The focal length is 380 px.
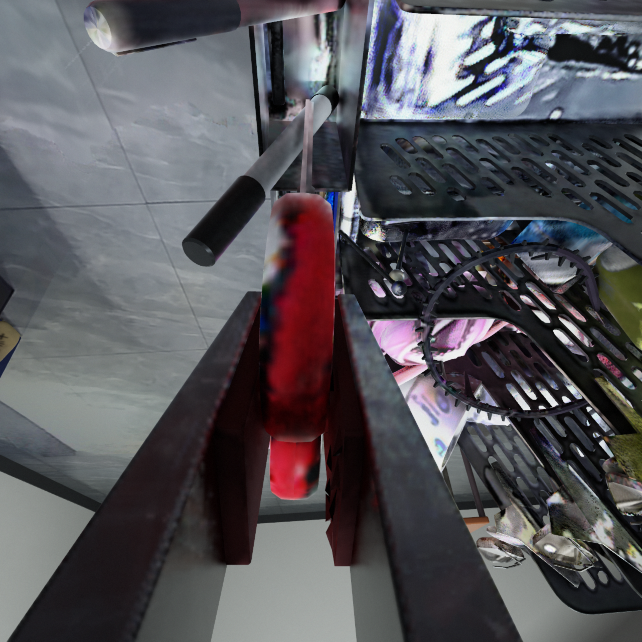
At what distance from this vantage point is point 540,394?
0.984ft

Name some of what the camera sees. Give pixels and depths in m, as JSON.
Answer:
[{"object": "black hair band", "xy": [564, 255], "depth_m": 0.225}, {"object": "red handled scissors", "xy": [300, 417], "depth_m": 0.047}, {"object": "ball-tipped pin", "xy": [395, 289], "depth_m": 0.225}]

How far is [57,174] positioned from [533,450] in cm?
128.7

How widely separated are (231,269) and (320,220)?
4.526 feet

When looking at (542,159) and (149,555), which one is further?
(542,159)

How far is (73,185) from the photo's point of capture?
108.2 cm

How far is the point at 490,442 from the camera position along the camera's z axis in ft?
1.193

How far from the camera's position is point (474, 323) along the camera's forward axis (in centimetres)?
26.4

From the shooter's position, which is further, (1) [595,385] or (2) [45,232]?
(2) [45,232]

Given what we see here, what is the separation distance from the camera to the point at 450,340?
0.862ft

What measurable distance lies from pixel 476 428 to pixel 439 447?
0.106 metres

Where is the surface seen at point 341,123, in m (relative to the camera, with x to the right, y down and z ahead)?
(0.012, -0.112, 0.212)

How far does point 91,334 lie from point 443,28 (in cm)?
179.9

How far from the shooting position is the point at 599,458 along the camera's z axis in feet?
0.890

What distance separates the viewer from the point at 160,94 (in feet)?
2.978

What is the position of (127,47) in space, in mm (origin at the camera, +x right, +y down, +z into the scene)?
(-48, -68, 94)

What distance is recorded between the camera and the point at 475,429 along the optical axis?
1.219 ft

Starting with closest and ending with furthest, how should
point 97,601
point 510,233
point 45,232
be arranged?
point 97,601 → point 510,233 → point 45,232
